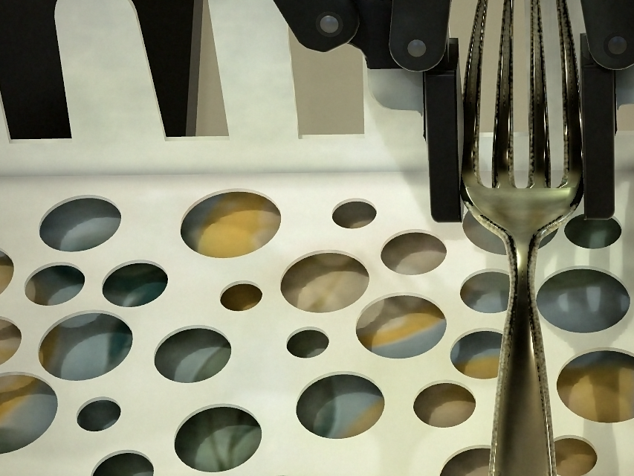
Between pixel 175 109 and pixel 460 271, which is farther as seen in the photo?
pixel 175 109

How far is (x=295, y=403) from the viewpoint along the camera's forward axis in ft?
1.362

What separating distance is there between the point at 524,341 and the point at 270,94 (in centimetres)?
14.2

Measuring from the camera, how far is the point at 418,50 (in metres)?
0.369

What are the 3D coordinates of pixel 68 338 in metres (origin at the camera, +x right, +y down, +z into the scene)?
(-0.065, 0.026, 0.456)

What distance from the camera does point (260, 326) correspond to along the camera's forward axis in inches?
17.11

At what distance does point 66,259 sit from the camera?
0.460 m

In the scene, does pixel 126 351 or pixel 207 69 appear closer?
pixel 126 351

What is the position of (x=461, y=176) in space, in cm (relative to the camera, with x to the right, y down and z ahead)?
(3.2, -1.4, 39.0)

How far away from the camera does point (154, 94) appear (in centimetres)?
46.6

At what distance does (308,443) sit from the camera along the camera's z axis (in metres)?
0.406

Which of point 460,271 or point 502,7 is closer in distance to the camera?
point 460,271

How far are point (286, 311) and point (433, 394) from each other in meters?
0.043

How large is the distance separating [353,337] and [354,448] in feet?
0.115

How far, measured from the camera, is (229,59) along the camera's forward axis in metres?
0.456

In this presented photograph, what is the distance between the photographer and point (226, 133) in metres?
1.675

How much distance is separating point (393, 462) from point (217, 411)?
5.4 cm
